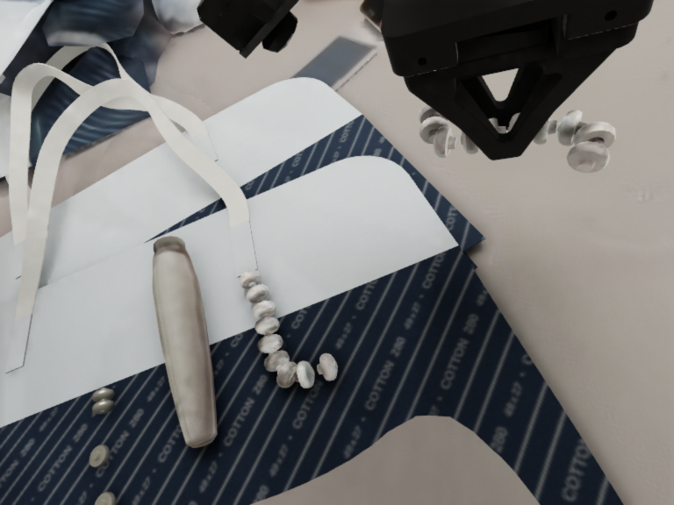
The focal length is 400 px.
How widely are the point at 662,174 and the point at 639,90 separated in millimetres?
74

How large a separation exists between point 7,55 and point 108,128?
0.114 metres

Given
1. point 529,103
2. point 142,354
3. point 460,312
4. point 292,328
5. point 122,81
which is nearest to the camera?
point 529,103

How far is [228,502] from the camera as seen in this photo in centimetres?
22.6

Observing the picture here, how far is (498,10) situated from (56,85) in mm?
620

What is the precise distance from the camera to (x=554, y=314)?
0.731ft

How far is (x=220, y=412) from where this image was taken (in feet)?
0.814

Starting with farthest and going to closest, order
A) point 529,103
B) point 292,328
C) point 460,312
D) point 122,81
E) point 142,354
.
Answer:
point 122,81 > point 142,354 > point 292,328 > point 460,312 > point 529,103

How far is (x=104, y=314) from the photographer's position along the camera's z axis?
31.9 centimetres

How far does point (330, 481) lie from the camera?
216 mm

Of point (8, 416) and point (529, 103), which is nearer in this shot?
point (529, 103)

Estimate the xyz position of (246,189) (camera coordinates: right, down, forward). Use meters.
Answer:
(-0.077, -0.053, 0.345)

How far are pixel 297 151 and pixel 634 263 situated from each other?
0.253m

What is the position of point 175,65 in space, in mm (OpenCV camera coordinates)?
(-209, -242, 523)

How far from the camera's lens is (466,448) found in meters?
0.204

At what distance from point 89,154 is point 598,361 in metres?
0.530

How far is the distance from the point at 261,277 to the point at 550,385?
18.9 centimetres

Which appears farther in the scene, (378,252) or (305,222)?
(305,222)

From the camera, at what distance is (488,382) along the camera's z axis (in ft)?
0.700

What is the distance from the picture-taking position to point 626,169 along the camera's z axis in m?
0.252

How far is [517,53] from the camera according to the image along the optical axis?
0.129m

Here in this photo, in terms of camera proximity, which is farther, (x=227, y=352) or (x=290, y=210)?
(x=290, y=210)

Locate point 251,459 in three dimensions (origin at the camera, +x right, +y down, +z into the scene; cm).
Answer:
(-4.9, 11.9, 23.2)
